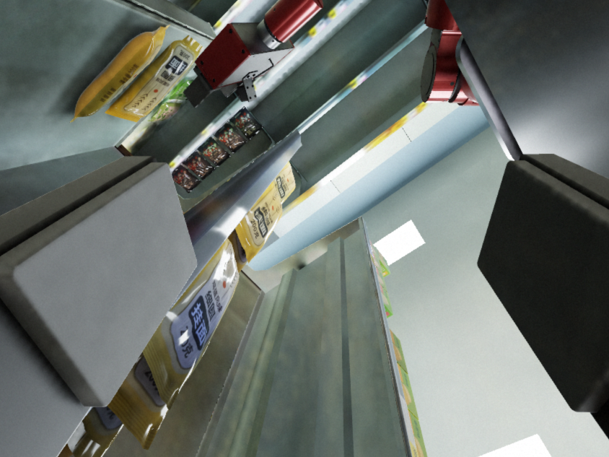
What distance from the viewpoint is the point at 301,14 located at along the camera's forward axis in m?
0.419

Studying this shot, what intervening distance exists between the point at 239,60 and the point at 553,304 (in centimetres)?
46.9

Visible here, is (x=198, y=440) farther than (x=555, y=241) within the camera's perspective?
Yes

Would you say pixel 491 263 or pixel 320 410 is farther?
pixel 320 410

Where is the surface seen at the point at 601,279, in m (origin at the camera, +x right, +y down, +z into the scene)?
(0.039, 0.007, 0.036)

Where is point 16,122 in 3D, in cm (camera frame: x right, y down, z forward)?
(-43.4, -16.0, 50.4)

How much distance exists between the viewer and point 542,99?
25.2 centimetres

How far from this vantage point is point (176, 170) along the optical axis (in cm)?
188.3

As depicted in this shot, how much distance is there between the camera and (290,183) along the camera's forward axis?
0.750m

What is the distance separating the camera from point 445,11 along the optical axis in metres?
0.462

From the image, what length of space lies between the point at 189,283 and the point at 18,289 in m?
0.185

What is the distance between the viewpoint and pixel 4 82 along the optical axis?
16.60 inches

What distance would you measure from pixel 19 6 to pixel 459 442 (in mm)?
1963

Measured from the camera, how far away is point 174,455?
519 millimetres

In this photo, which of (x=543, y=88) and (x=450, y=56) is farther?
(x=450, y=56)

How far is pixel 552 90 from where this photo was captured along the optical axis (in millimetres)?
233

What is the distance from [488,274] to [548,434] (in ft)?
5.681
